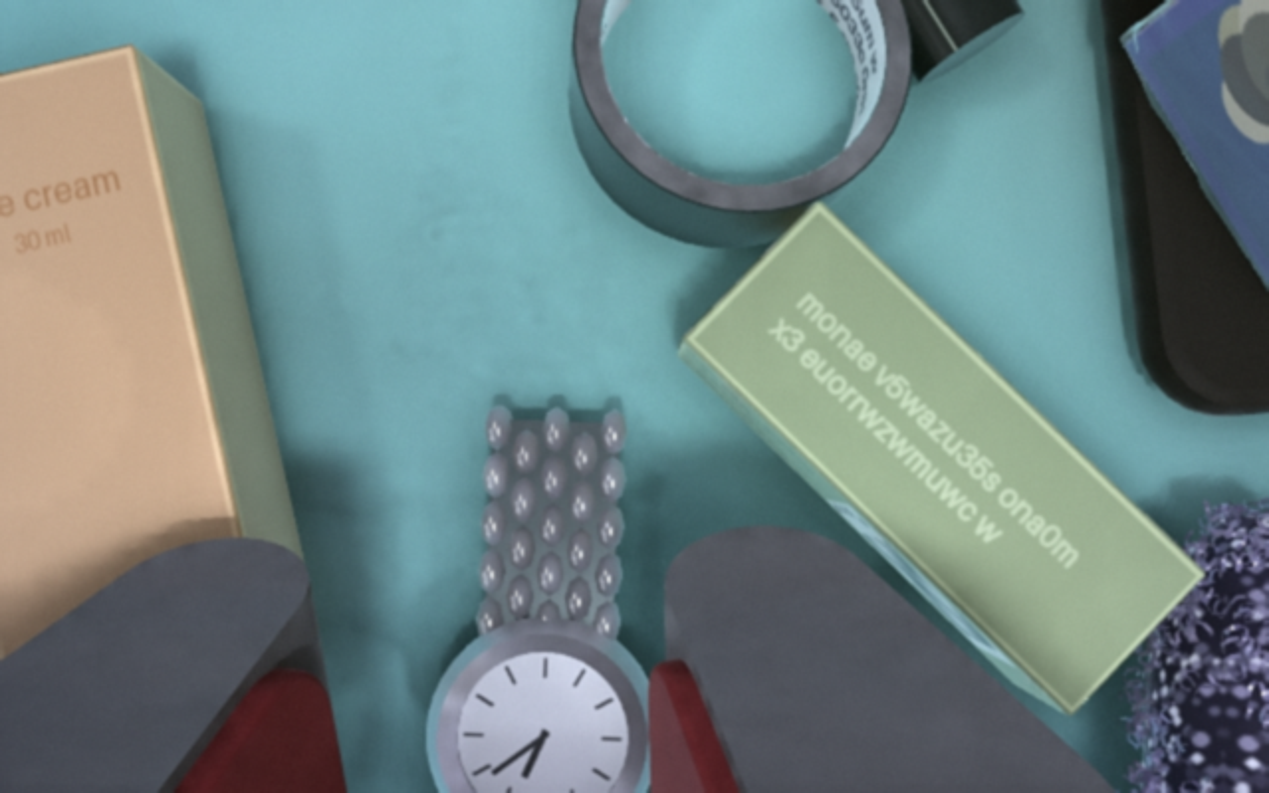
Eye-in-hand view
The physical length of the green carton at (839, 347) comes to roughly six centimetres.
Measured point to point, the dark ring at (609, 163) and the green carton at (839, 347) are three centimetres apart.
